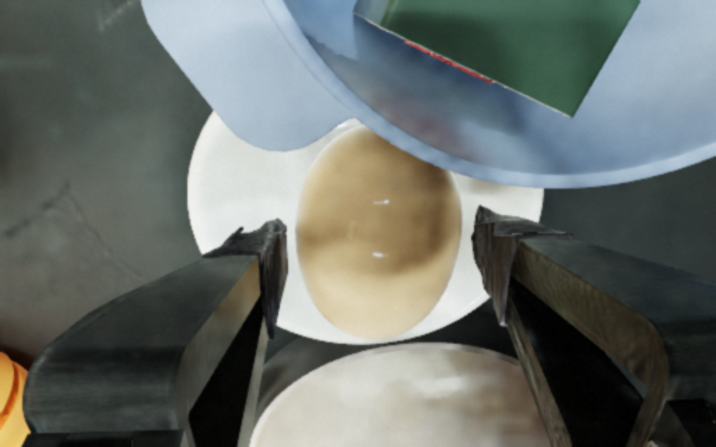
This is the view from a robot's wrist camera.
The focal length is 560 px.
From where the picture was taken, the point at column 14, row 6 is about 13.5 cm away.
From the point at column 239, row 333 to the brown egg at column 358, row 193 it is 4.0 cm.
The point at column 32, row 387 and the point at column 14, row 6 sit about 10.6 cm from each other.
Judging by eye, the brown egg at column 358, row 193 is 12.2 cm from the camera.
The point at column 92, row 348 is at a depth of 7.5 cm.
